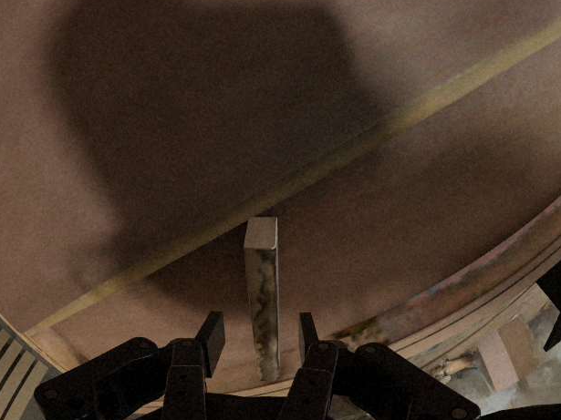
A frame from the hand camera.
The weathered wooden block near (268, 283) and the spot at (49, 193) sit about 151 millimeters from each other.
Comparing how far the spot at (448, 32) and the weathered wooden block near (268, 283) are from the camera, the nearer is the spot at (448, 32).
The camera sees the spot at (399, 242) at a depth of 198 millimeters.
The camera is separated from the spot at (371, 396) by 96 millimeters.
